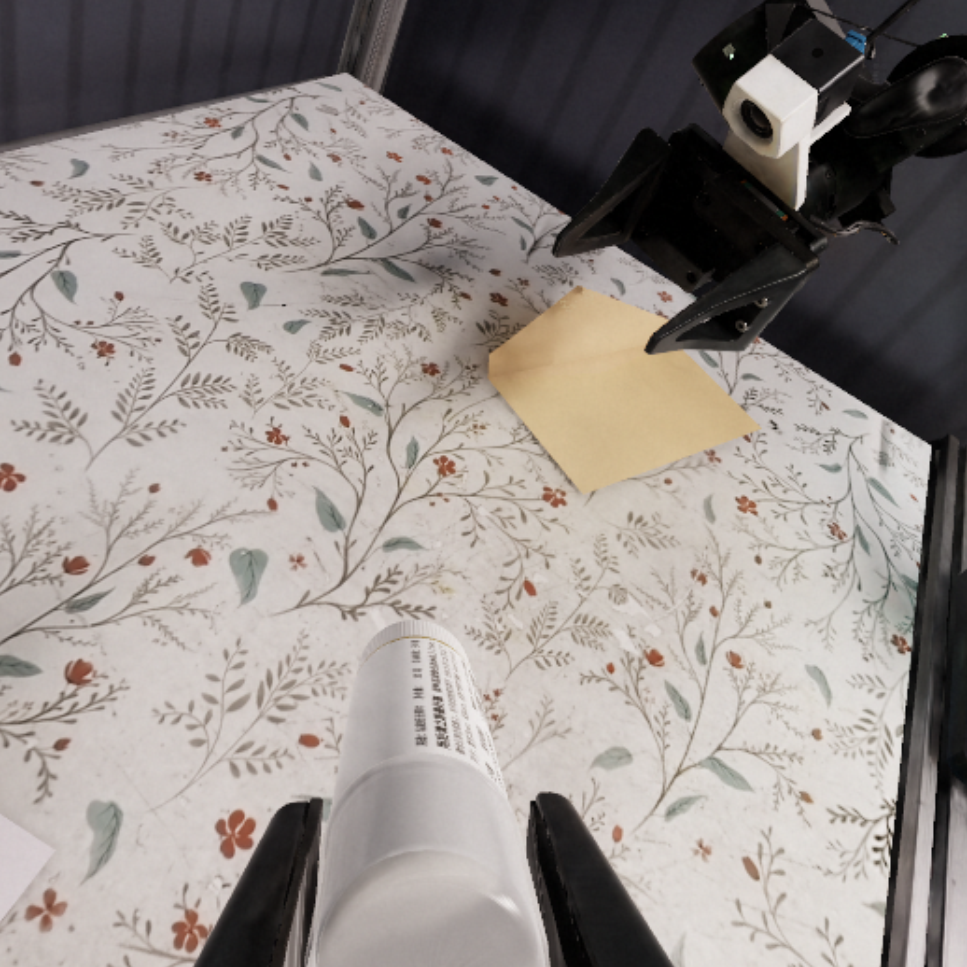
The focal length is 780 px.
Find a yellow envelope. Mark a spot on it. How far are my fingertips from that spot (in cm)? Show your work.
Where the fingertips would meet: pixel (422, 844), depth ≈ 9.5 cm
Yellow envelope: pixel (644, 420), depth ≈ 58.9 cm
Forward = object depth - fingertip depth = 58.9 - 9.5 = 49.4 cm
Right of the fingertips ≈ 16.9 cm
Down from the fingertips ≈ -5.9 cm
Straight-line distance = √(forward² + right² + down²) = √(49.4² + 16.9² + (-5.9)²) = 52.5 cm
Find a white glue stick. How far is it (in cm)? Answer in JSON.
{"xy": [415, 678], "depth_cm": 13.0}
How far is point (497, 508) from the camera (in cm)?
47.9
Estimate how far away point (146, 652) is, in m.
0.34
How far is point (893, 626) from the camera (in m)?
0.53
